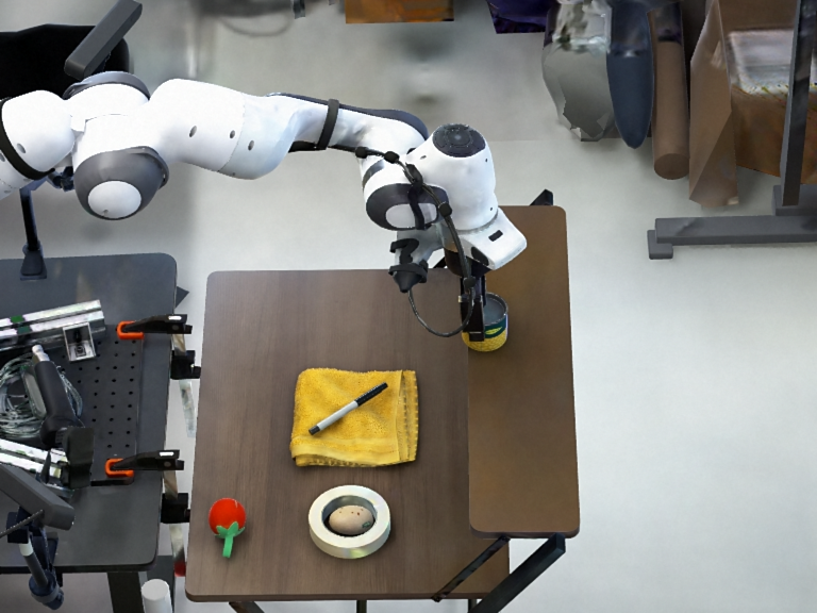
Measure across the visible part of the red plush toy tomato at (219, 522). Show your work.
Actual span ≈ 4.8 cm
Edges: (208, 517), (239, 533)
Span in the image = √((239 - 208)² + (533 - 517)²) = 35 px
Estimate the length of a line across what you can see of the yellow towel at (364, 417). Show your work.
Actual span ≈ 18.0 cm
Edges: (293, 417), (418, 417)
Span in the image = 418 - 293 = 125 px
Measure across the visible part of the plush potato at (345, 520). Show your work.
Actual span ≈ 6.1 cm
Edges: (329, 520), (373, 520)
Span in the image = 373 - 329 = 44 px
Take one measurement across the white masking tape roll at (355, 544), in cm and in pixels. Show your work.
Actual span ≈ 11.3 cm
Edges: (309, 522), (390, 522)
Span in the image = 390 - 309 = 81 px
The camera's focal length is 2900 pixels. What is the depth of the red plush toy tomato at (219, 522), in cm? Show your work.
Distance = focal length · actual span / span in the image = 2900 · 4.8 / 35 = 397.7 cm
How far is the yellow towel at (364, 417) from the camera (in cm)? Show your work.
Distance = focal length · actual span / span in the image = 2900 · 18.0 / 125 = 417.6 cm
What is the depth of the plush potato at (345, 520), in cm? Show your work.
Distance = focal length · actual span / span in the image = 2900 · 6.1 / 44 = 402.0 cm
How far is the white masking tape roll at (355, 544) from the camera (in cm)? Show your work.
Distance = focal length · actual span / span in the image = 2900 · 11.3 / 81 = 404.6 cm
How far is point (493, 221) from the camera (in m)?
3.95
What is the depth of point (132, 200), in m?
3.75
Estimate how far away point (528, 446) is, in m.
4.00
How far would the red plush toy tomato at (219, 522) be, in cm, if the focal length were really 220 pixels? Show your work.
Distance = focal length · actual span / span in the image = 220 · 4.8 / 35 = 30.2 cm
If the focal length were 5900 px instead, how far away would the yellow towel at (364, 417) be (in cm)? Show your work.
Distance = focal length · actual span / span in the image = 5900 · 18.0 / 125 = 849.6 cm
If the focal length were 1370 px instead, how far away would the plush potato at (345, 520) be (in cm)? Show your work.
Distance = focal length · actual span / span in the image = 1370 · 6.1 / 44 = 189.9 cm
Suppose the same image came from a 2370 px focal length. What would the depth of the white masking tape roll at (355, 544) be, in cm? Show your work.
Distance = focal length · actual span / span in the image = 2370 · 11.3 / 81 = 330.6 cm
